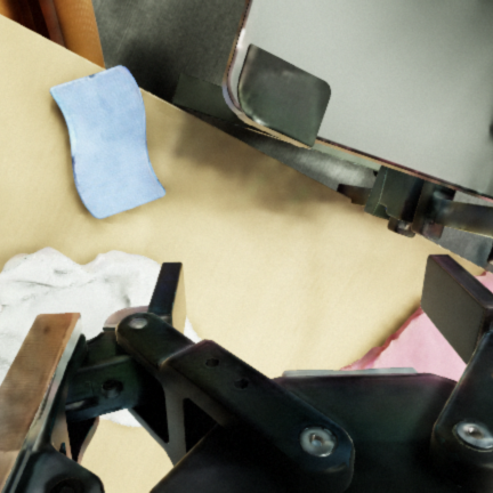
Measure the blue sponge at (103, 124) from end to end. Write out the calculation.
Real size ≈ 10.6 cm
Endpoints: (90, 75), (127, 209)
Size in the image = √((127 − 90)² + (209 − 75)²) = 139 px
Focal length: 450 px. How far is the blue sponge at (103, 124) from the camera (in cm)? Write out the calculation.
Depth = focal length × real size ÷ size in the image = 450 × 10.6 ÷ 139 = 34.3 cm
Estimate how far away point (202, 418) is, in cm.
9.8
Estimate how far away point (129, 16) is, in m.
1.021
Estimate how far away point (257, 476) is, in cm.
7.3
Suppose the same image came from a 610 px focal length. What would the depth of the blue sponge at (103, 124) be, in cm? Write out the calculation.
Depth = focal length × real size ÷ size in the image = 610 × 10.6 ÷ 139 = 46.5 cm
